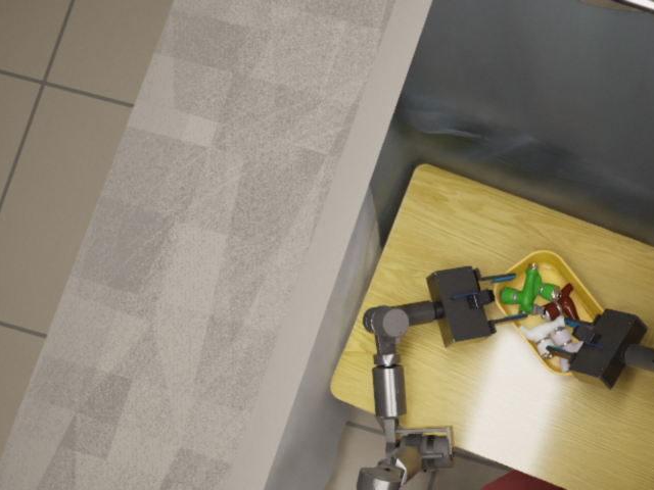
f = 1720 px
Of the green faucet at (518, 295) and the spot at (636, 131), which lies nearer to the camera? Use a full sentence.
Comparing how far the green faucet at (518, 295) and the spot at (636, 131) are from the camera, the nearer is the spot at (636, 131).
Of the spot at (73, 33) and the spot at (460, 92), which lies nearer to the camera? Use a full sentence.
Comparing how far the spot at (73, 33) and the spot at (460, 92) are from the camera, the nearer is the spot at (460, 92).
For the log: distance between the spot at (460, 92) and the green faucet at (518, 295), in cm? Round it. Use a full sentence.
The actual distance between the spot at (460, 92) and the green faucet at (518, 295) is close to 57 cm.
Estimate depth: the spot at (409, 323). Report lengths in cm. Round it. Tell me briefly.
The depth of the spot at (409, 323) is 326 cm.
Determine whether the spot at (565, 356) is positioned at a distance of less than 400 cm from the camera. Return a boolean.
True
Check whether the distance from the camera to the spot at (319, 370) is below 200 cm. Return a boolean.
False
From the spot at (565, 356), how far is the spot at (73, 33), in cm? Round it. Use a full sentence.
Measured point to point, the spot at (565, 356) and the spot at (73, 33) are 182 cm apart.
What's the distance to the spot at (514, 165) from the camera position, in cm? Round it. Tell me briefly.
The depth of the spot at (514, 165) is 323 cm.
